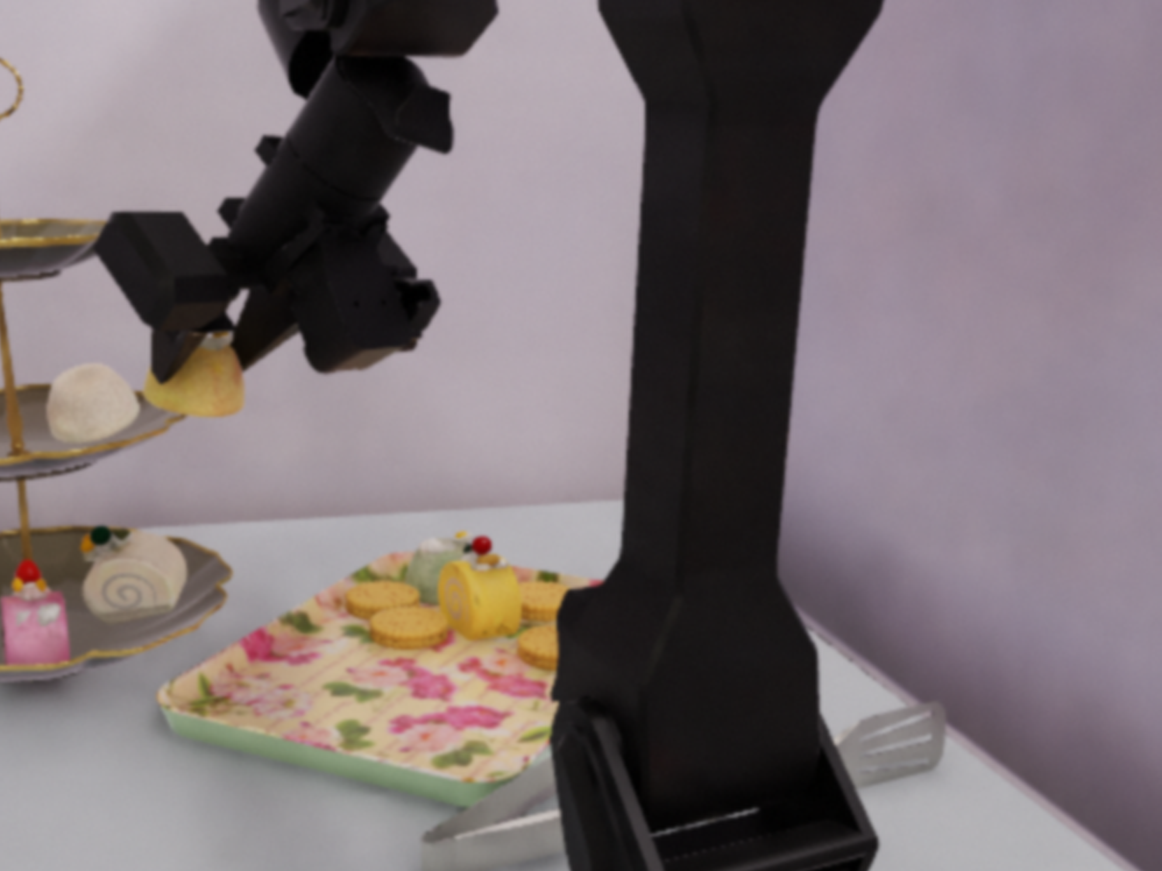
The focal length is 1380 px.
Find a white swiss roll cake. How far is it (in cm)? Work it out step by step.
Position in the image: (152, 564)
Edge pixels: (89, 575), (186, 575)
Size in pixels = 186 − 89 = 97 px
Physical size ≈ 6.0 cm
Depth = focal length × physical size ÷ size in pixels = 1380 × 6.0 ÷ 97 = 85.4 cm
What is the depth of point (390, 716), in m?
0.746
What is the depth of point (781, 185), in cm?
39.9
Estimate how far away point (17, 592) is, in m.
0.784
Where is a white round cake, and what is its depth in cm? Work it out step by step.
Position in the image: (82, 411)
Edge pixels: (46, 416), (129, 388)
Size in pixels = √((129 − 46)² + (416 − 388)²) = 88 px
Physical size ≈ 5.4 cm
Depth = focal length × physical size ÷ size in pixels = 1380 × 5.4 ÷ 88 = 84.7 cm
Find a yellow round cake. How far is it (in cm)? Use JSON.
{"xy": [210, 364], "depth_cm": 74.2}
